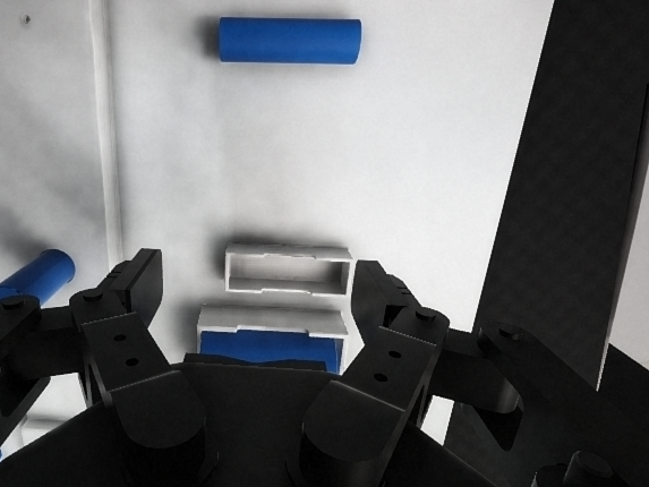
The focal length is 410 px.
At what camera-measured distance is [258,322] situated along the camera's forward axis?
0.587ft

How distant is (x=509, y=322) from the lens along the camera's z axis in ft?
0.73

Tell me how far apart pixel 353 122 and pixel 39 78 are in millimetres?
123

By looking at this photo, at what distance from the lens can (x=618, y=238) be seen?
214 millimetres

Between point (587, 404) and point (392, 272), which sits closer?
point (587, 404)

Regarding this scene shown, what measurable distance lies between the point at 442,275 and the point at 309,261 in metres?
0.06

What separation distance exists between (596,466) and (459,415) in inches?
6.84

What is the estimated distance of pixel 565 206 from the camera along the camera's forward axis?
205 millimetres

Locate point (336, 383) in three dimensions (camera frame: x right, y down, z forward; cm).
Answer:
(0.1, 2.4, 7.1)

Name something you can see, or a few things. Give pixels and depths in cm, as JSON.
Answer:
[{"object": "thin blue cylinder", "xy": [233, 40], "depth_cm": 14.0}]

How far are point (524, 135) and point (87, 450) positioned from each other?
193 millimetres

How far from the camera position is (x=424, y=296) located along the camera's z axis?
0.20m

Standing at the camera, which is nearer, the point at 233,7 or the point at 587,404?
the point at 587,404

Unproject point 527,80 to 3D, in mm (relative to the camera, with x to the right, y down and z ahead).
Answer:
(74, -63, 177)

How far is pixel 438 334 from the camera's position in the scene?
107 mm

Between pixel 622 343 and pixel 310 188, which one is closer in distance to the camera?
pixel 310 188

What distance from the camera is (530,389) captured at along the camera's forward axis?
94 millimetres

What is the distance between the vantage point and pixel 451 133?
0.18 m
